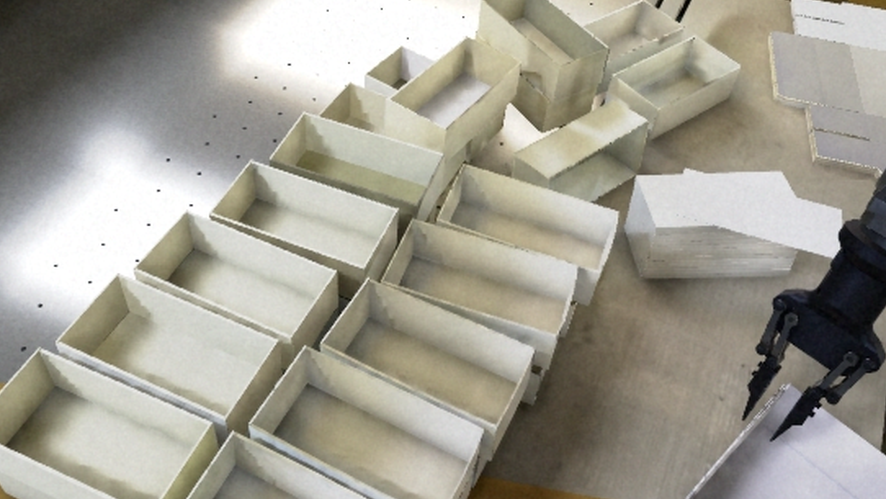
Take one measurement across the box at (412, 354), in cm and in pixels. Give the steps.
Real span ≈ 16.2 cm
Endpoints: (338, 317), (517, 407)
Span in pixels = √((517 - 338)² + (407 - 317)²) = 200 px
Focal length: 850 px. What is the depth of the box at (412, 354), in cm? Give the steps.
Distance = focal length × real span / span in pixels = 850 × 16.2 / 200 = 68.8 cm
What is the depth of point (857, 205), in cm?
97.7
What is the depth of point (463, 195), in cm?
85.4
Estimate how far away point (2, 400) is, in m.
0.627
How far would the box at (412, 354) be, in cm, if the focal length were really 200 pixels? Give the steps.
Distance = focal length × real span / span in pixels = 200 × 16.2 / 200 = 16.2 cm
